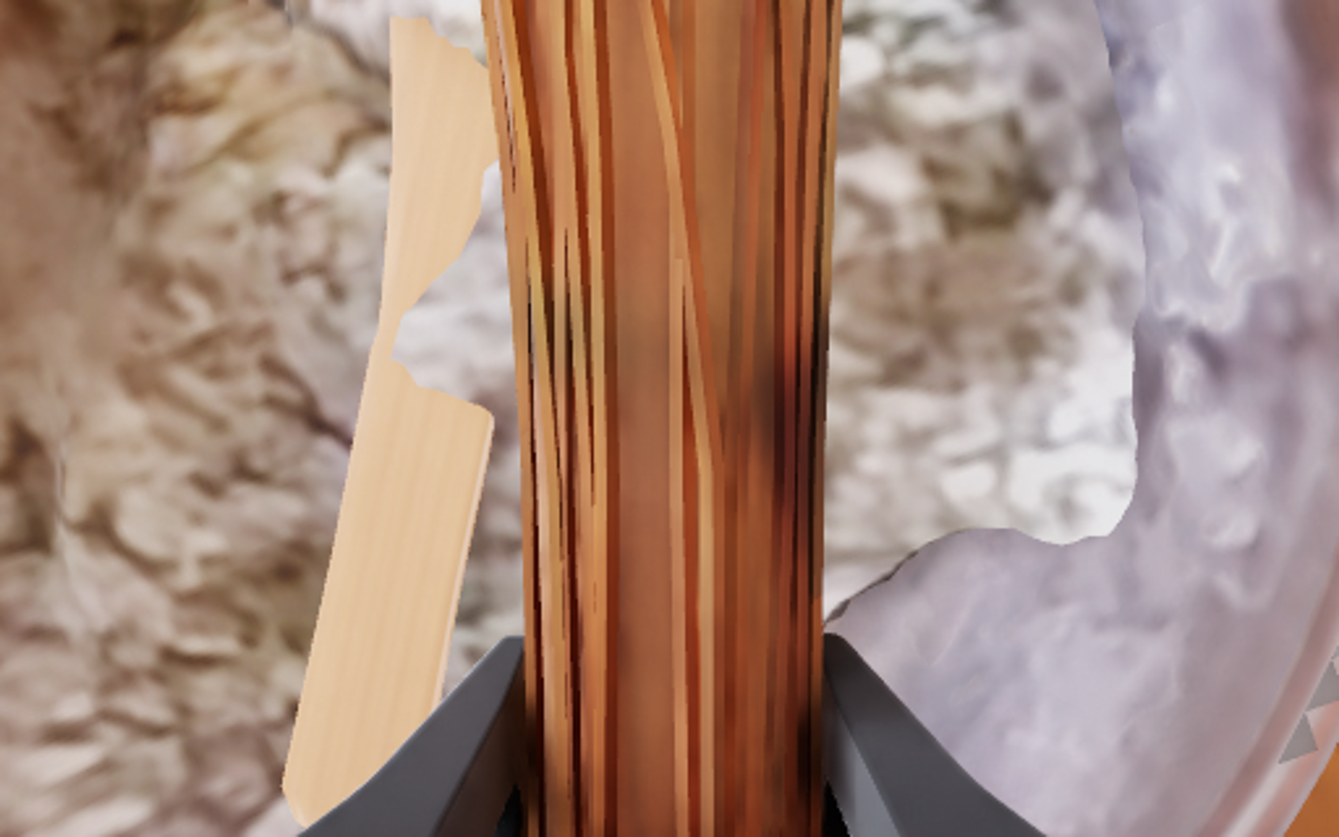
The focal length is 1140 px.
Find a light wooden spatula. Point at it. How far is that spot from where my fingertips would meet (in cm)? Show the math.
Where the fingertips would meet: pixel (671, 679), depth ≈ 12.0 cm
Light wooden spatula: pixel (380, 665), depth ≈ 20.8 cm
Ahead = object depth - fingertip depth = 20.8 - 12.0 = 8.8 cm
Right of the fingertips ≈ -5.3 cm
Down from the fingertips ≈ 1.8 cm
Distance = √(ahead² + right² + down²) = √(8.8² + (-5.3)² + 1.8²) = 10.4 cm
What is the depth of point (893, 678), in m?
0.237
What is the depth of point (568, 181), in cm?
9.2
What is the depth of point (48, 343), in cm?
22.4
